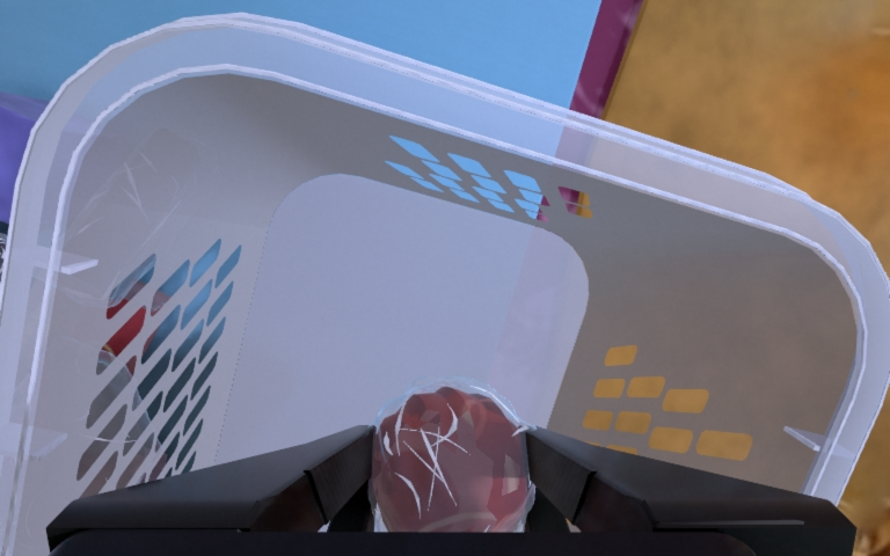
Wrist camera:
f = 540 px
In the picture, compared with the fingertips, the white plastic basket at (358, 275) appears higher.
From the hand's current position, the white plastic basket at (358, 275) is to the left.
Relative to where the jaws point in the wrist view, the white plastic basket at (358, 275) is 0.8 inches up.
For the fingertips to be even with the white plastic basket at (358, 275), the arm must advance 4.5 inches.
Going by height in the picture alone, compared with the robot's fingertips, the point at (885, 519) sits lower.
